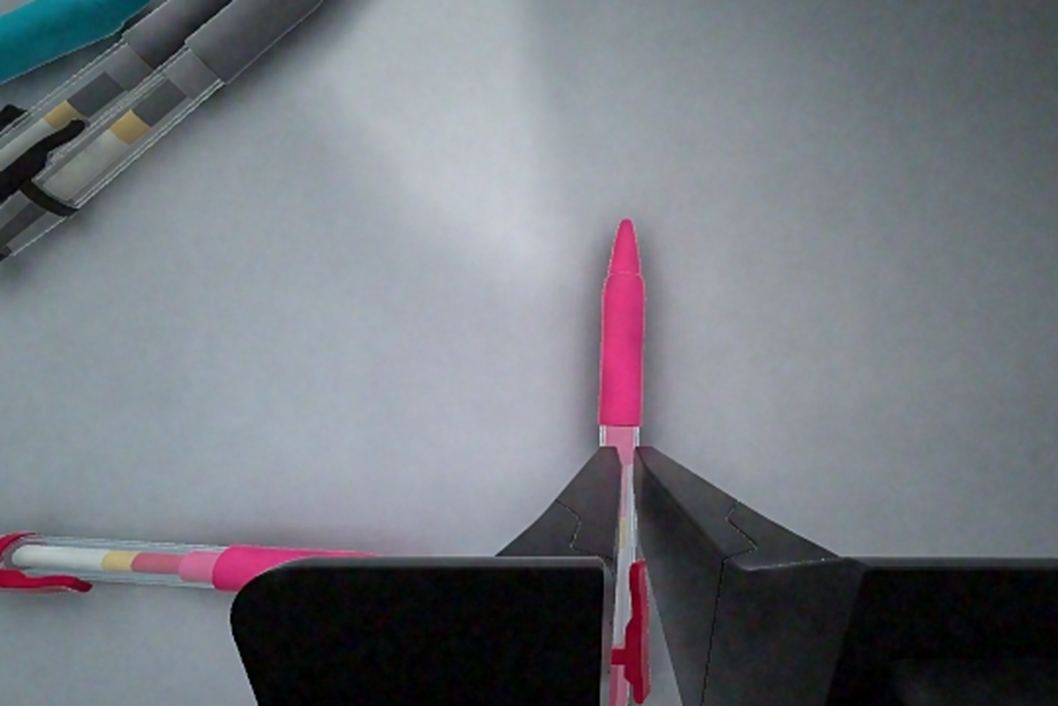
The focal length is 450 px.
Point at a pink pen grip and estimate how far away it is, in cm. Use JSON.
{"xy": [616, 413], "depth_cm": 11.6}
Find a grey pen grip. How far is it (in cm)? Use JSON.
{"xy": [162, 24], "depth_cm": 12.5}
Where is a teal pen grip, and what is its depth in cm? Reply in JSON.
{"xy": [65, 26], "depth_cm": 12.8}
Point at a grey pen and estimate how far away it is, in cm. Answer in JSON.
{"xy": [61, 177], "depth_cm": 12.3}
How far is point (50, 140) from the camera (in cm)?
12.0
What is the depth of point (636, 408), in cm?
11.8
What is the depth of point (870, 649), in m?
0.035
